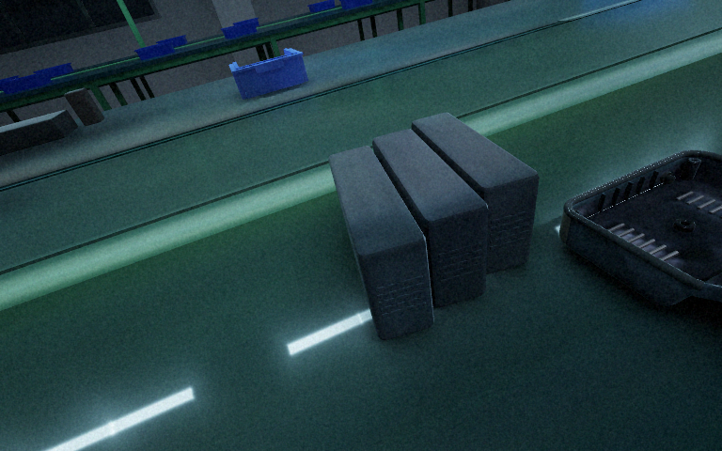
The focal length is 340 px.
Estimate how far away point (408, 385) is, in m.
0.140
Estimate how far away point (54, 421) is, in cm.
15.9
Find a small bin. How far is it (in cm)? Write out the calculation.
Location: (258, 77)
Edge pixels: (235, 81), (303, 63)
Span in the image = sqrt((303 - 235)**2 + (81 - 63)**2) = 70 px
True span ~ 13.4 cm
Distance = focal length * true span / span in the image = 340 * 13.4 / 70 = 65.1 cm
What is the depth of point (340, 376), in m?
0.150
